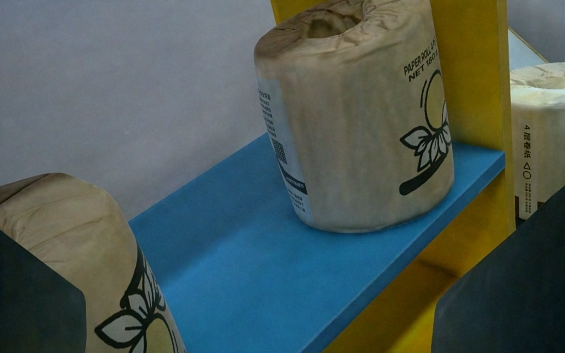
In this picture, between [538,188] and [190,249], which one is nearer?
[190,249]

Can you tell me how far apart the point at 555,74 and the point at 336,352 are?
331 millimetres

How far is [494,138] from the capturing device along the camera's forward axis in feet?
1.27

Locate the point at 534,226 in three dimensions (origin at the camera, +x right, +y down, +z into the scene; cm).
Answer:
(2.9, 0.6, 6.5)

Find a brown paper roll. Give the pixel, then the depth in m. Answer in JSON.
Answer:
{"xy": [340, 85], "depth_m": 0.291}

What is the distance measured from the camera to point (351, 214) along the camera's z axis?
0.34m

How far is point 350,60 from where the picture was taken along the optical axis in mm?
283

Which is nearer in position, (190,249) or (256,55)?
(256,55)

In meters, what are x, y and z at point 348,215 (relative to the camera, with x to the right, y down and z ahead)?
(0.040, 0.024, 0.339)

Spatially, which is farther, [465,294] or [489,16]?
[489,16]

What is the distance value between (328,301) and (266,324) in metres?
0.04

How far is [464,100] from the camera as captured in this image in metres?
0.39

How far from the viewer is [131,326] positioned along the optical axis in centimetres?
20.6

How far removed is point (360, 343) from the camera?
0.44 meters

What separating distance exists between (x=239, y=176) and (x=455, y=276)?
0.20m

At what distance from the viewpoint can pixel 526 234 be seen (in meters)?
0.07

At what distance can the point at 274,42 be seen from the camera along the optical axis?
329 millimetres

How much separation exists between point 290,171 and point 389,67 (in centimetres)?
9.4
